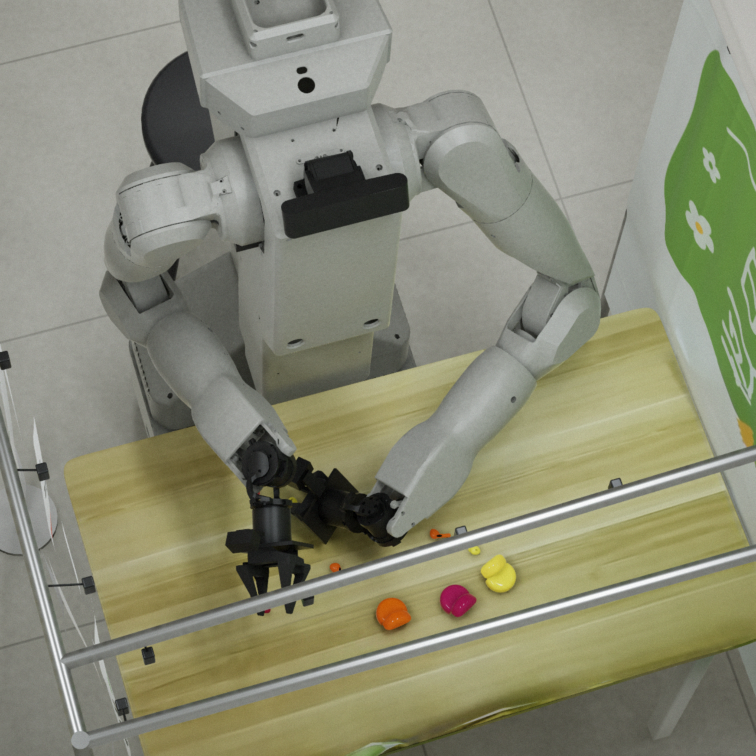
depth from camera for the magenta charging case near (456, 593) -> approximately 13.3 feet
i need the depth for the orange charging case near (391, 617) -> approximately 13.2 feet
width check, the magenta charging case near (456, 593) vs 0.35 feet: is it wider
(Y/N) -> N
